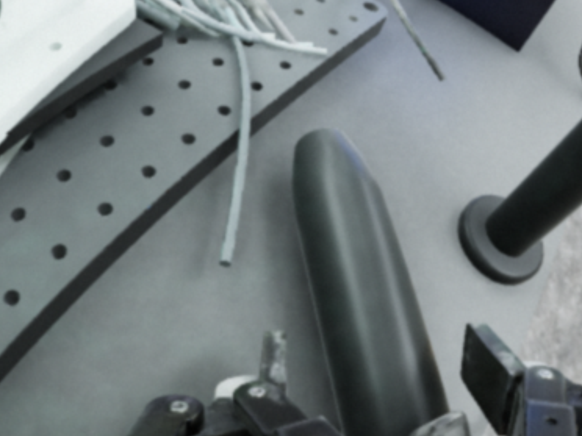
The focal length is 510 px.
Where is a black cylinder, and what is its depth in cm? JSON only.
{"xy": [388, 352], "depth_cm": 16.5}
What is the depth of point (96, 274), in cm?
18.6
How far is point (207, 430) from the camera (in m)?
0.113
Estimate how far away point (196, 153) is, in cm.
20.9
